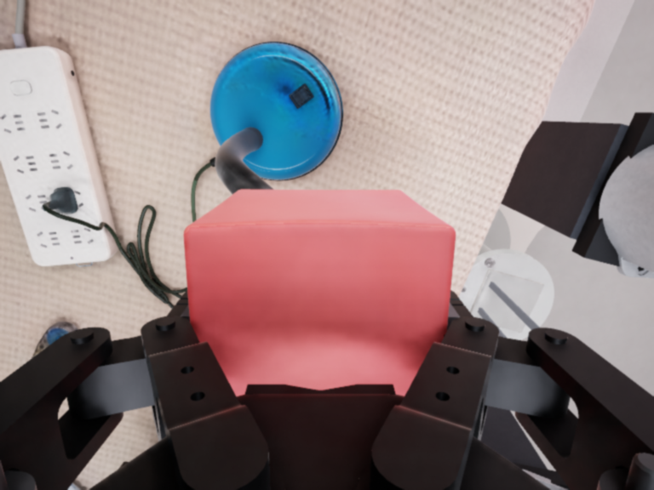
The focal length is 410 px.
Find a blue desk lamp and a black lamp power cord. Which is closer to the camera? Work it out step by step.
Blue desk lamp: pixel (271, 84), depth ≈ 42.5 cm
Black lamp power cord: pixel (145, 275), depth ≈ 49.6 cm
Compare the depths: 42.5 < 49.6
Answer: blue desk lamp
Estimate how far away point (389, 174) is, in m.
0.482
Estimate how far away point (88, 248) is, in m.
0.473
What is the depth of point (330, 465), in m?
0.067
